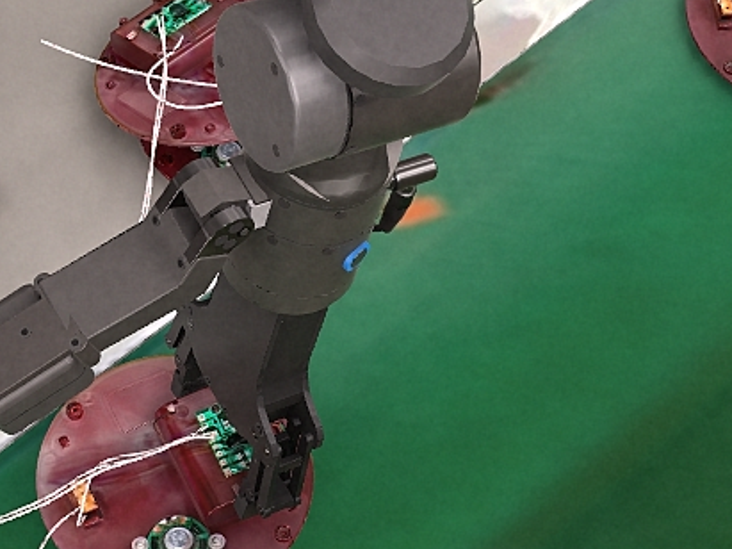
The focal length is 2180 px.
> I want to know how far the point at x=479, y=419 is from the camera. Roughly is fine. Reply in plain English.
Maybe 107 cm.
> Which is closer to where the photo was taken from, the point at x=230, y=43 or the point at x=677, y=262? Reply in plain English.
The point at x=230, y=43, by the look of it.
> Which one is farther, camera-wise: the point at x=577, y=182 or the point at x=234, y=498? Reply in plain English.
My answer is the point at x=577, y=182.
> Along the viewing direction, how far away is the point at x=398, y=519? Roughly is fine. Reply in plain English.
Roughly 104 cm.
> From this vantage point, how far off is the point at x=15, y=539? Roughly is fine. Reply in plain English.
Somewhere near 102 cm.
